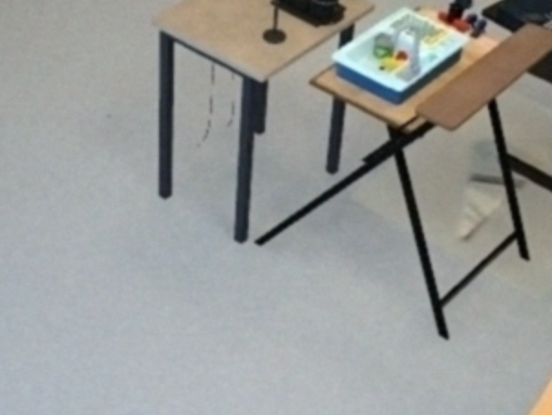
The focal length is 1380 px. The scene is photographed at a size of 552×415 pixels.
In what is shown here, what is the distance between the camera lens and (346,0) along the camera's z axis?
4.598 metres

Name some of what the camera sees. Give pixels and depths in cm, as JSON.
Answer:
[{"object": "light blue toy sink", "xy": [362, 63], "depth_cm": 424.5}, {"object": "yellow dish rack", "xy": [428, 44], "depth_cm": 424.8}]

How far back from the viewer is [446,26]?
4.327 metres

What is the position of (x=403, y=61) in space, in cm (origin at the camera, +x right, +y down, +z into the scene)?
(38.8, -44.7, 421.2)

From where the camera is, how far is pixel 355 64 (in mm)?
4130

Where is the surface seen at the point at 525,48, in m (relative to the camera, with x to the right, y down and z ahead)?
(0.770, -0.491, 4.235)

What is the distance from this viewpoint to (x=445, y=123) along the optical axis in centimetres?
390.8

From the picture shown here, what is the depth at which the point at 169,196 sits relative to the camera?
4.906m

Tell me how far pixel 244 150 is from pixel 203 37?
39.2 centimetres

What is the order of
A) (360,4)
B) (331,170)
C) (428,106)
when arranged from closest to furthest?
(428,106) < (360,4) < (331,170)

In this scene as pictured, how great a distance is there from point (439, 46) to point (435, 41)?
7.3cm

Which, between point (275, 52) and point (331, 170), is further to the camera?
point (331, 170)

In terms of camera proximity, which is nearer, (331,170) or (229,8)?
(229,8)

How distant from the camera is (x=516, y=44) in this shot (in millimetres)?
4248

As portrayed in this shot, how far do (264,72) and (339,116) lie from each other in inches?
27.57

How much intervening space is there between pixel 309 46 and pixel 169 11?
48.1 centimetres

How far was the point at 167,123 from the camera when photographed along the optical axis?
4686mm

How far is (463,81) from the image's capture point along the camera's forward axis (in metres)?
4.076
